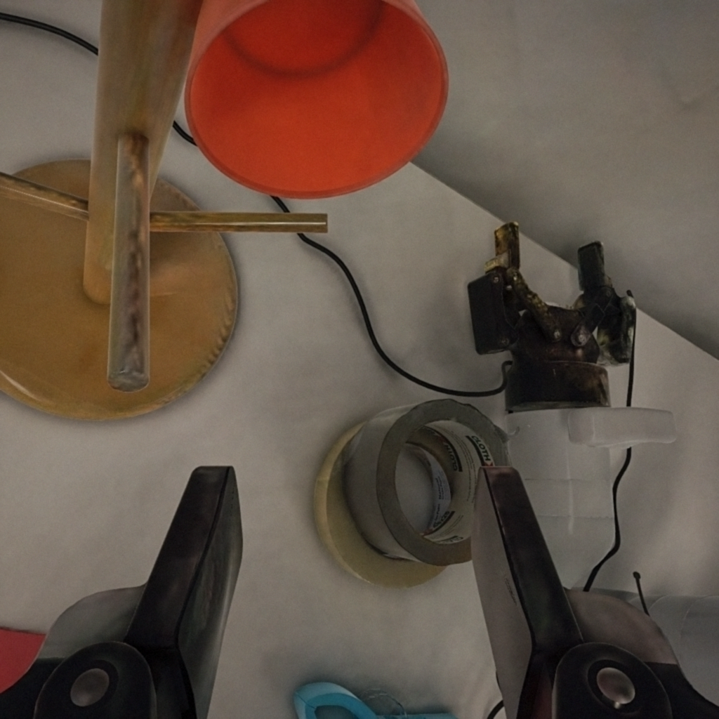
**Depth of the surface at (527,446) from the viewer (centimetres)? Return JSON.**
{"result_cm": 44.7}

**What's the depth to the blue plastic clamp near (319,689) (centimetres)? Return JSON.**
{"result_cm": 38.0}

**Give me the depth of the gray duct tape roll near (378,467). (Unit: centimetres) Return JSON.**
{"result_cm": 35.7}

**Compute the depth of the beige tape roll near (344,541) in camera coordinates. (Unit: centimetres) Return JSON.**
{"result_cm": 39.3}

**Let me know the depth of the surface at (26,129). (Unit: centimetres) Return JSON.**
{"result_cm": 37.3}

